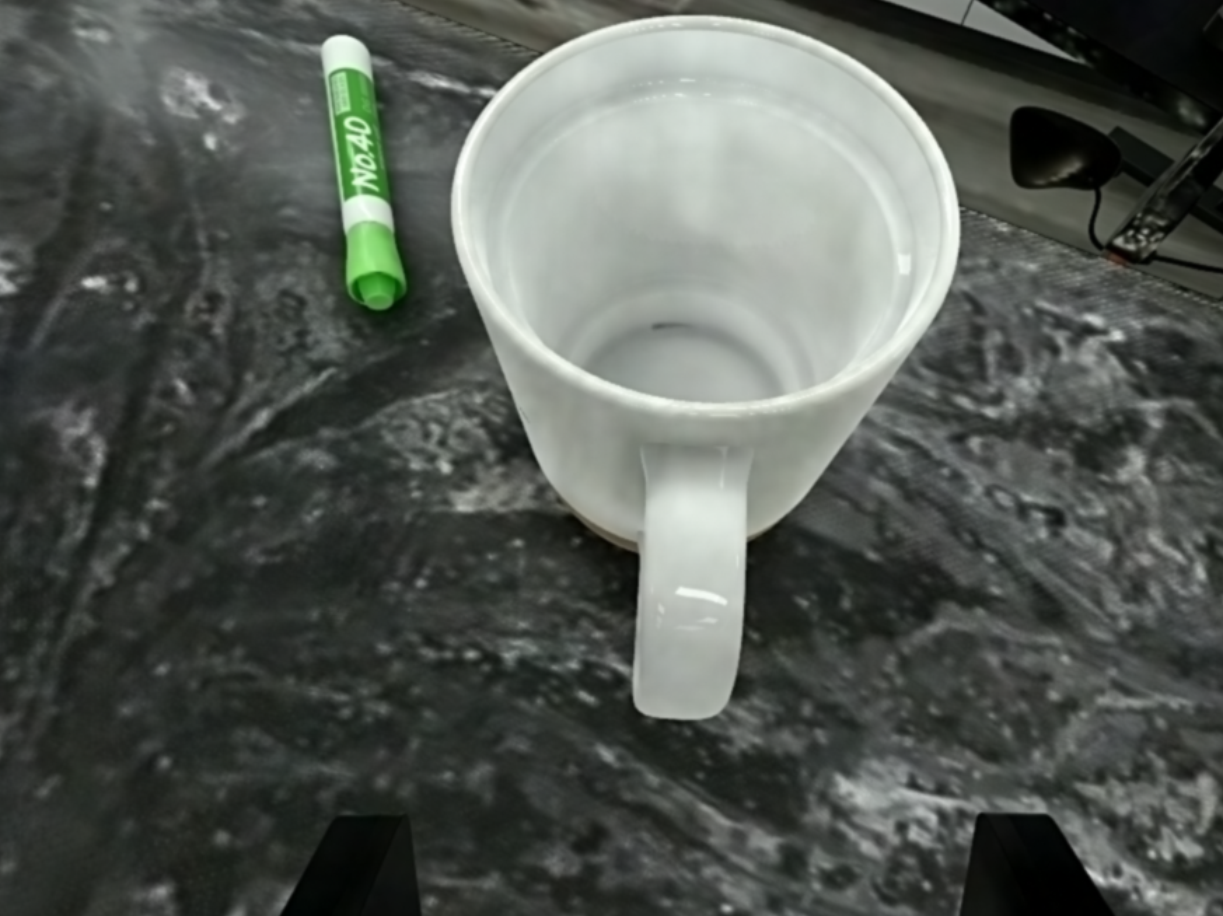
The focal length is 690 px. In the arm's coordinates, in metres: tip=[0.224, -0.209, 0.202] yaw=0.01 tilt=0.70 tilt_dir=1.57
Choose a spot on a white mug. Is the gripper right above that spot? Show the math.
White mug: at (635, 174)
Going straight down, the gripper lands at: (662, 781)
Offset right in the picture ≈ -0.009 m
Offset up in the picture ≈ 0.133 m
Picture right, in the arm's axes = (cos(yaw), sin(yaw)) = (cos(0.01), sin(0.01)) = (1.000, 0.010)
Picture up, in the arm's axes = (-sin(yaw), cos(yaw)) = (-0.010, 1.000)
Move = offset right · picture right + offset up · picture up = -0.009 · (1.000, 0.010) + 0.133 · (-0.010, 1.000) = (-0.010, 0.133) m
New position = tip + move = (0.224, -0.209) + (-0.010, 0.133) = (0.214, -0.076) m
Length of the move = √((-0.010)² + 0.133²) = 0.133 m
Lined up (within 0.02 m)? 0.133 ≥ 0.02, so no
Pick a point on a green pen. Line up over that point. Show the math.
Green pen: at (373, 189)
Going straight down, the gripper lands at: (662, 781)
Offset right in the picture ≈ -0.101 m
Offset up in the picture ≈ 0.187 m
Picture right, in the arm's axes = (cos(yaw), sin(yaw)) = (cos(0.01), sin(0.01)) = (1.000, 0.010)
Picture up, in the arm's axes = (-sin(yaw), cos(yaw)) = (-0.010, 1.000)
Move = offset right · picture right + offset up · picture up = -0.101 · (1.000, 0.010) + 0.187 · (-0.010, 1.000) = (-0.103, 0.186) m
New position = tip + move = (0.224, -0.209) + (-0.103, 0.186) = (0.121, -0.023) m
Length of the move = √((-0.103)² + 0.186²) = 0.213 m
Lined up already (within 0.02 m)? 0.213 ≥ 0.02, so no
